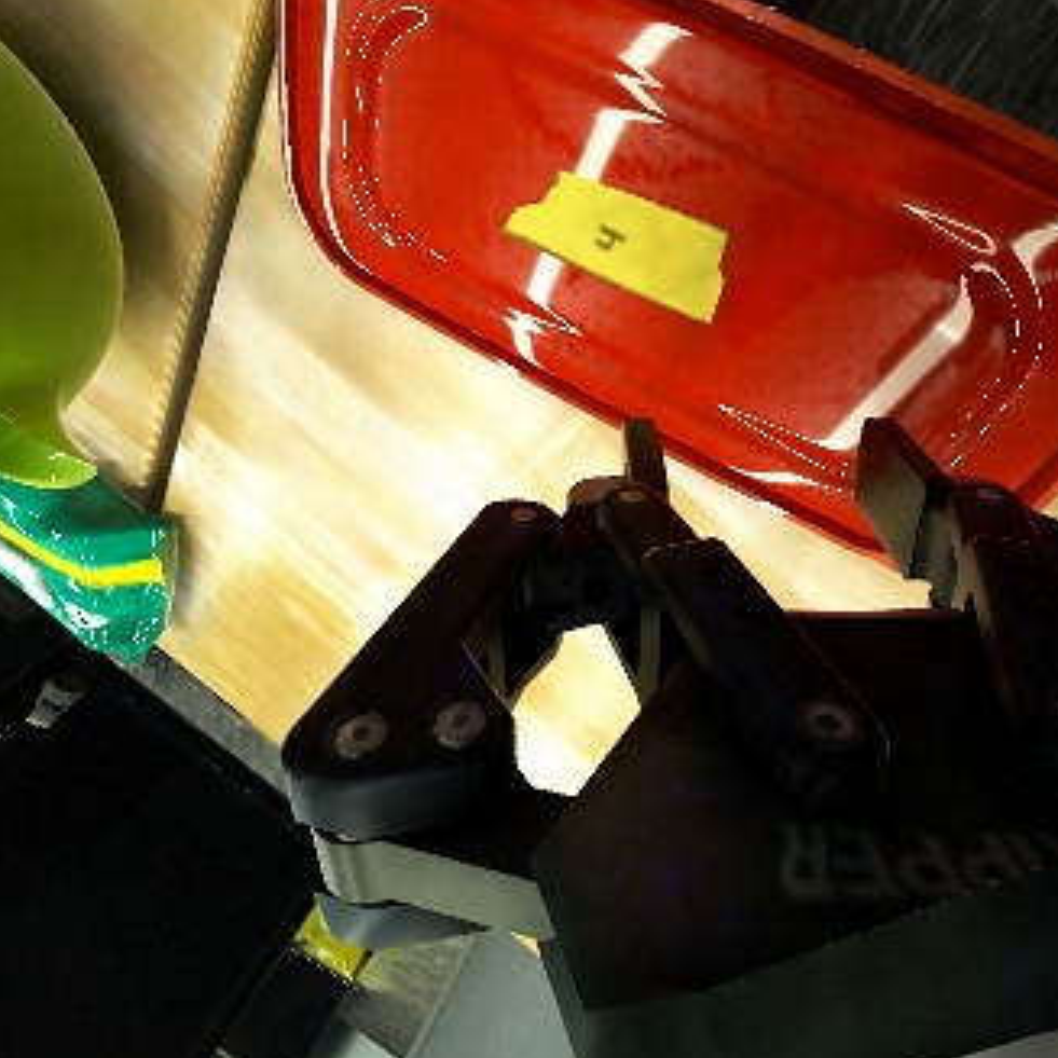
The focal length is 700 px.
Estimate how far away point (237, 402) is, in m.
0.324
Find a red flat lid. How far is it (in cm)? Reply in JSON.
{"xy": [512, 140], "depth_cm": 18.0}
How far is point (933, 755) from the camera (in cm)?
7.4
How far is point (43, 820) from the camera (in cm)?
104.1
